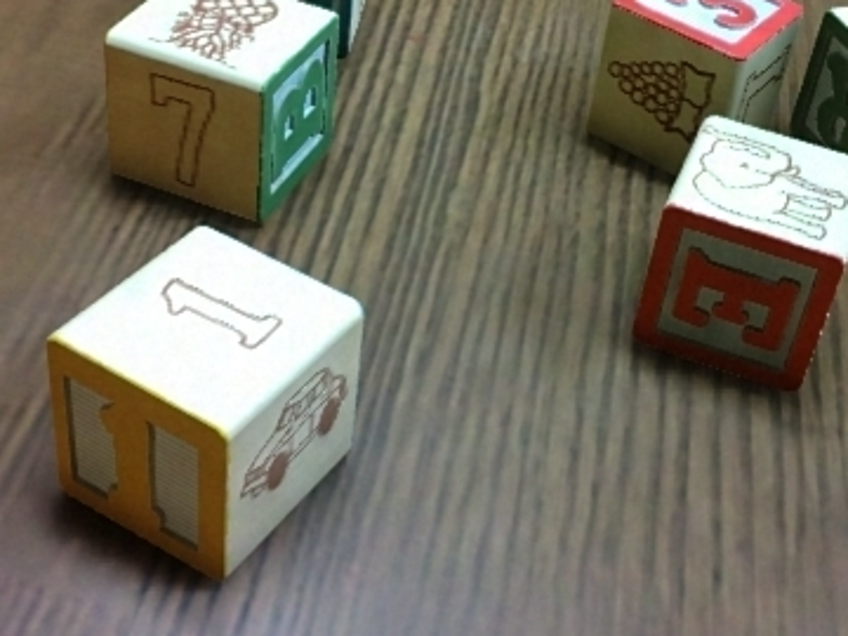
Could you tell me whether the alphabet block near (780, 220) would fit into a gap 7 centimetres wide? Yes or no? Yes.
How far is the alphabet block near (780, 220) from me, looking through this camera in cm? 22.1 centimetres.
